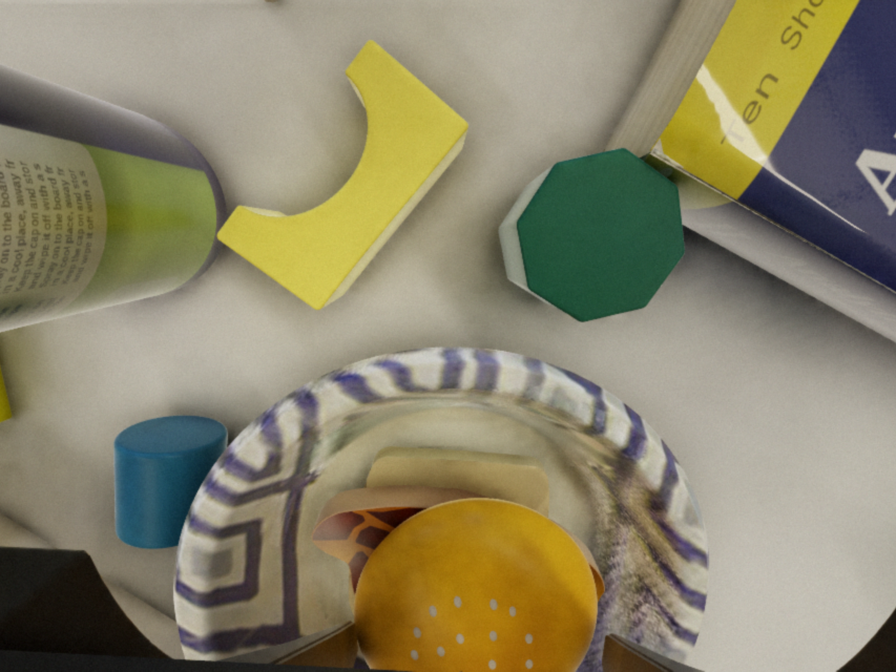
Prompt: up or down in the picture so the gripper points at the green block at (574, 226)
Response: That's a move up.

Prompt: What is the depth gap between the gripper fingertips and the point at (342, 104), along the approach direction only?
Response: Approximately 4.3cm.

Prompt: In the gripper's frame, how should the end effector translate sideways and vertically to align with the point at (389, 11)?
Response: The in-plane displacement from the gripper axis to the point at (389, 11) amounts to 2.7cm to the left and 17.5cm up.

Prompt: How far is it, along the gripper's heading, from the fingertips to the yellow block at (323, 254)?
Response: 0.9cm from the fingertips.

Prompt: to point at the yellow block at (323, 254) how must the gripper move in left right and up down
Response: Move the gripper 3.9cm to the left and 11.3cm up.

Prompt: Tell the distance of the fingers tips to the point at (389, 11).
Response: roughly 18.3cm

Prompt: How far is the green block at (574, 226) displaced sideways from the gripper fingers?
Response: Roughly 2.1cm to the right for the green block at (574, 226).

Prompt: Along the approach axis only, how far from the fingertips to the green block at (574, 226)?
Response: Around 0.6cm forward.

